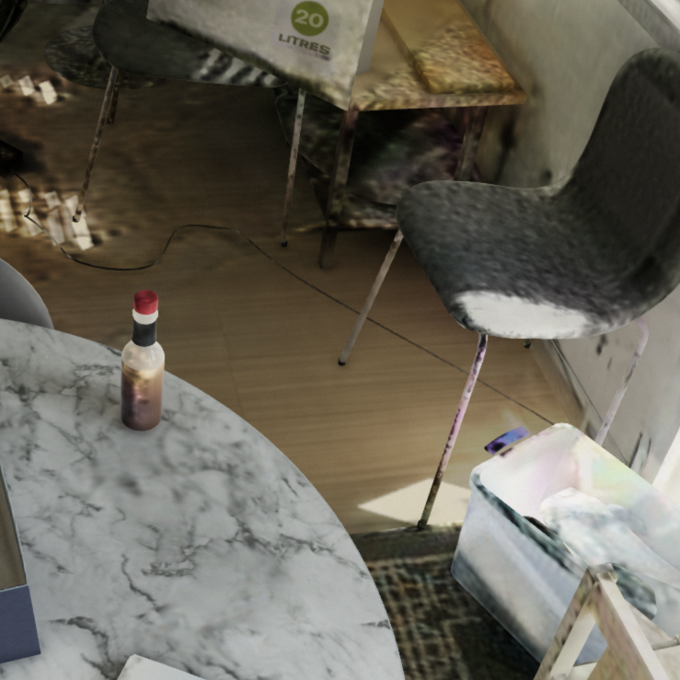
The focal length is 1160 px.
**Question:** How far is it from the tote bag at <293, 0> over to the chair at <489, 270>?
**Answer:** 73 centimetres

**Question:** What depth would a depth sensor at the camera report for the tote bag at <293, 0>?
**Answer:** 239 centimetres

**Question:** I want the one farther from the camera, the spot at pixel <148, 628> or the chair at <489, 270>.
**Answer:** The chair at <489, 270>

**Question:** Let me know whether the spot at pixel <431, 63> is farther from the camera than 390 centimetres. Yes or no?
**Answer:** No

**Question:** How far does the spot at pixel <628, 629> lie from the point of view of this shot?
**Answer:** 145 centimetres

**Question:** Estimate depth: the spot at pixel <455, 211>.
**Answer:** 221 centimetres

**Question:** Which is nearer to the camera, would you say: the spot at pixel <667, 144> or the spot at pixel <305, 281>?
**Answer:** The spot at pixel <667, 144>

